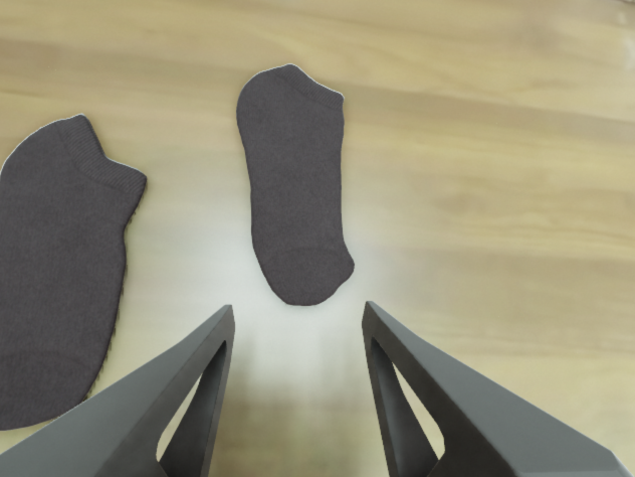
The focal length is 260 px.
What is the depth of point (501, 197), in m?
0.220
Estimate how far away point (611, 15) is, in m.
0.295
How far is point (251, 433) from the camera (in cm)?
15.9
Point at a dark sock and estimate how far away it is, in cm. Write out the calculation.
Pixel: (58, 293)
Opposite edges: (2, 430), (94, 129)
Apparent size = √((94 - 2)² + (430 - 129)²) = 315 px
Real size ≈ 18.8 cm
Depth = focal length × real size / apparent size = 260 × 18.8 / 315 = 15.5 cm
